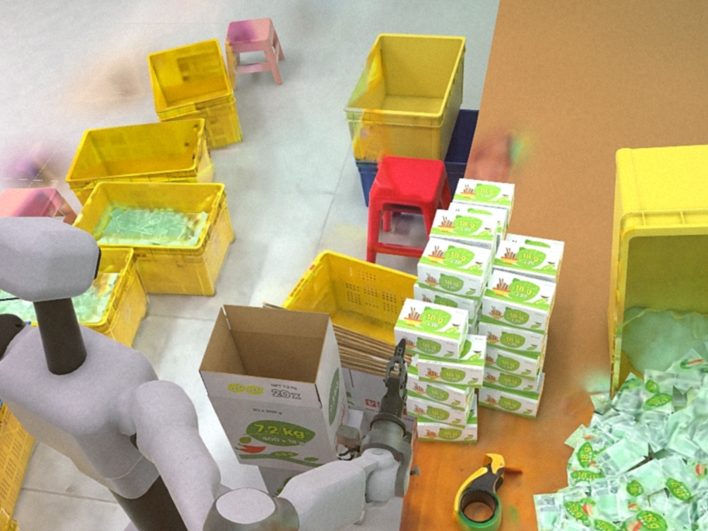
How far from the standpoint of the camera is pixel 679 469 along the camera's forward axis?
63.76 inches

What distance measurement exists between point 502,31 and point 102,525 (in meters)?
2.406

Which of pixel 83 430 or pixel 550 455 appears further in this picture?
pixel 550 455

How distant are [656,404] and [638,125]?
120.6cm

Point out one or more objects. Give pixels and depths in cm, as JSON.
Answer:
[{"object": "yellow crate", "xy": [417, 114], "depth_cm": 281.4}, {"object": "white green product box", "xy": [435, 334], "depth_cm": 156.3}, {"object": "cardboard carton", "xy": [286, 422], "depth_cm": 191.1}]

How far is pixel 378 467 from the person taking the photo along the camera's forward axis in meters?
1.355

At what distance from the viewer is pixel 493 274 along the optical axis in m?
1.662

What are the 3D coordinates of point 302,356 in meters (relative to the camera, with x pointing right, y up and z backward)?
(-0.141, -0.252, -2.049)

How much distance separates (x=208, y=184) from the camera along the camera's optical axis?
3146mm

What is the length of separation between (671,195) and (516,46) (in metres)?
1.676

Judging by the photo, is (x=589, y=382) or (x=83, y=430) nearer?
(x=83, y=430)

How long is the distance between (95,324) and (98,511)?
0.639m

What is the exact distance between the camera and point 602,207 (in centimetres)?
228.6

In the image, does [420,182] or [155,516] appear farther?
[420,182]

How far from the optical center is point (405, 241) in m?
3.220

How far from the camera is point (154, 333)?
3006 millimetres

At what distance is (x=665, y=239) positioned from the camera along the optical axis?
177.1 centimetres

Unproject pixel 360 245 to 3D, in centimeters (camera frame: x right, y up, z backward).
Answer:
(3.0, 8.8, -323.2)
